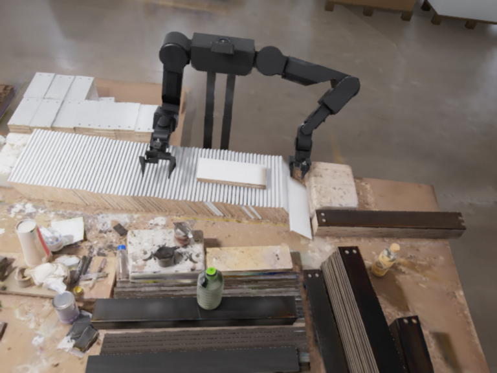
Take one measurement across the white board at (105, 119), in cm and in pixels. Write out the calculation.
True size ≈ 13.3 cm
Edges: (97, 118), (116, 121)
Size in the image = √((116 − 97)² + (121 − 118)²) = 19 px
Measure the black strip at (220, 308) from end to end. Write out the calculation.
True size ≈ 65.0 cm
Edges: (93, 310), (296, 307)
Size in the image = √((296 − 93)² + (310 − 307)²) = 203 px
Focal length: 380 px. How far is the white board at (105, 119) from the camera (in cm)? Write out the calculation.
Distance from the camera = focal length × true size ÷ size in the image = 380 × 13.3 ÷ 19 = 266.0 cm
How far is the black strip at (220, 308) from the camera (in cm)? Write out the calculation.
Distance from the camera = focal length × true size ÷ size in the image = 380 × 65.0 ÷ 203 = 121.7 cm
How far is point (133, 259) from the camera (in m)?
1.388
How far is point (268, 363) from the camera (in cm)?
120.7
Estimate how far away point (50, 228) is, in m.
1.460
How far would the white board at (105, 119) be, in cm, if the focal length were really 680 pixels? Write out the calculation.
Distance from the camera = focal length × true size ÷ size in the image = 680 × 13.3 ÷ 19 = 476.0 cm
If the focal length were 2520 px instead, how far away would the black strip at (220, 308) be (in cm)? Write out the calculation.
Distance from the camera = focal length × true size ÷ size in the image = 2520 × 65.0 ÷ 203 = 806.9 cm
